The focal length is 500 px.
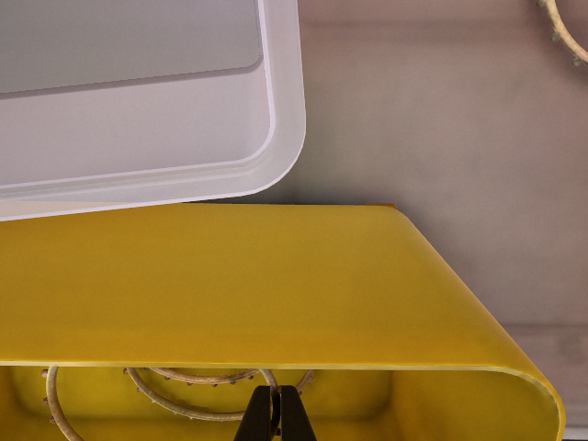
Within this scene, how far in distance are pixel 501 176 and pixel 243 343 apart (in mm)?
92

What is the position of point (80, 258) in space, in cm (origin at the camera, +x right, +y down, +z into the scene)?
(-4.0, 0.7, 9.3)

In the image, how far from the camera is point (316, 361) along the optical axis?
6.6cm

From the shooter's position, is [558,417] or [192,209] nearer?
[558,417]

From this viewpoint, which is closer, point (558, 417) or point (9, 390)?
point (558, 417)

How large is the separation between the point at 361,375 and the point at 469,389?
5.6 centimetres

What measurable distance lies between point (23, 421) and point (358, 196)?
12.1cm

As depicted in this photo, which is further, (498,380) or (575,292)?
(575,292)

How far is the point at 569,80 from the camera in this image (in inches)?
4.78

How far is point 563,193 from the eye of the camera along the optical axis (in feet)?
0.438

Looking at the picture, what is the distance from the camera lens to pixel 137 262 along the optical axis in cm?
9.2

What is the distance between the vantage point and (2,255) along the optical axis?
0.305ft

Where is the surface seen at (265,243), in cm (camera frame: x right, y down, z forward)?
(-0.6, 0.5, 10.2)

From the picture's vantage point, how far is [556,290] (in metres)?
0.146

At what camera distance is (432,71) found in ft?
0.394

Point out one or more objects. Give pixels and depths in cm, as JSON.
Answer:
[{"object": "thin gold bangle", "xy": [53, 400], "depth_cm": 11.5}]

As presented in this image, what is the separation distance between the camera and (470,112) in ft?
0.408

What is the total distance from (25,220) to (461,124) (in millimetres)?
106
